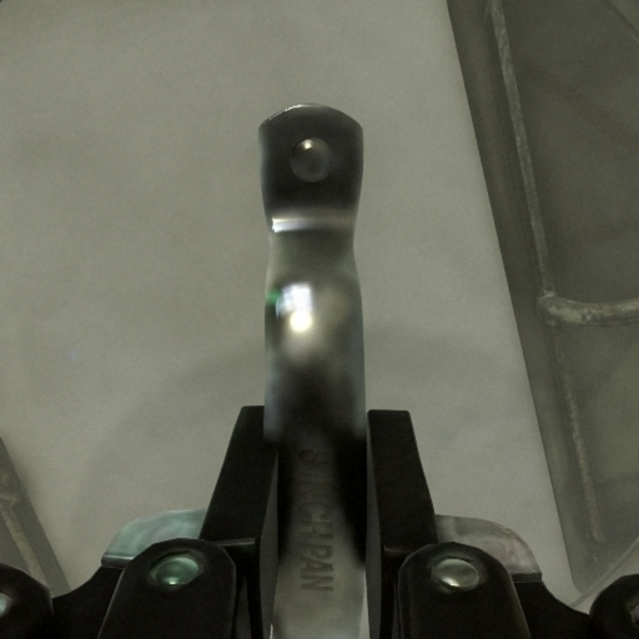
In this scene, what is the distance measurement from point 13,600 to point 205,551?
0.019 m

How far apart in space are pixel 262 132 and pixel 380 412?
51 millimetres

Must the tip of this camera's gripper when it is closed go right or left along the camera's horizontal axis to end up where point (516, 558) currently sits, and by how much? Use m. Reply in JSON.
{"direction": "right", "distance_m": 0.024}

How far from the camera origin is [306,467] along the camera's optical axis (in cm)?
10.0

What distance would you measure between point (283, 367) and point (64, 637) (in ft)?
0.143

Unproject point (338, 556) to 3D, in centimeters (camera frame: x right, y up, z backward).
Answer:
(0.3, -3.6, -10.5)

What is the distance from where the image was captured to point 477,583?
0.070 metres

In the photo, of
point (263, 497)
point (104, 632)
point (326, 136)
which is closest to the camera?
point (104, 632)

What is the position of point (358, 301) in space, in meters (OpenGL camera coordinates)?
(0.006, 0.003, -0.103)

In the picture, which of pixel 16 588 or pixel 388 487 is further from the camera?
pixel 388 487

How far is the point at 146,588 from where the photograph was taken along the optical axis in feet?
0.224

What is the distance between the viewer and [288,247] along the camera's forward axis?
11.2cm

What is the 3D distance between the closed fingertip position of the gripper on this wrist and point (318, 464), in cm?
1.8

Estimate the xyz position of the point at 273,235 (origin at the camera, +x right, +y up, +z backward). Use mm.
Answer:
(-8, 14, -116)

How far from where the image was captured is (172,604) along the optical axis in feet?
0.217

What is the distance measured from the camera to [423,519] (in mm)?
85

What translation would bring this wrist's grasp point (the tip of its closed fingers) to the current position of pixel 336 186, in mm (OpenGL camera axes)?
(4, 47, 0)

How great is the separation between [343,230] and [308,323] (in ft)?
0.080

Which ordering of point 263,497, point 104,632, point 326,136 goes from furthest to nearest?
point 326,136 → point 263,497 → point 104,632

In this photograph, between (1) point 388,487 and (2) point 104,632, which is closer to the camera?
(2) point 104,632

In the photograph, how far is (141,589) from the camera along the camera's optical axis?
0.068 metres

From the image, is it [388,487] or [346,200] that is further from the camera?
[346,200]

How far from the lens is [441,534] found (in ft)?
0.282

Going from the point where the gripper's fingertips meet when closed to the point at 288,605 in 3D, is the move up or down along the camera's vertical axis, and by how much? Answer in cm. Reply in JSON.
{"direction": "down", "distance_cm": 2.2}

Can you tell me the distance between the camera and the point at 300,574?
10.6 centimetres

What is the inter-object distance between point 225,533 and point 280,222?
5.5 cm
